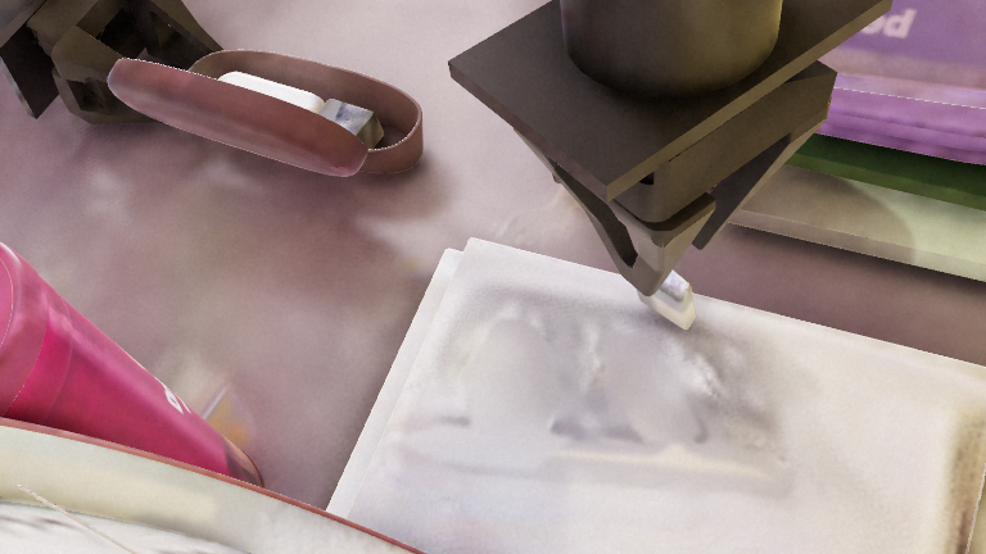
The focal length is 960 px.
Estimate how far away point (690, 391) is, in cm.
33.3
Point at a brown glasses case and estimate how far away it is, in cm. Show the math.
Pixel: (194, 91)
Edges: (114, 66), (423, 143)
Size in the image = √((423 − 114)² + (143 − 66)²) = 318 px
Physical size ≈ 15.4 cm
Depth = focal length × physical size ÷ size in the image = 960 × 15.4 ÷ 318 = 46.5 cm
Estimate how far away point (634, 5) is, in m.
0.223
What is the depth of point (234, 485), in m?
0.300
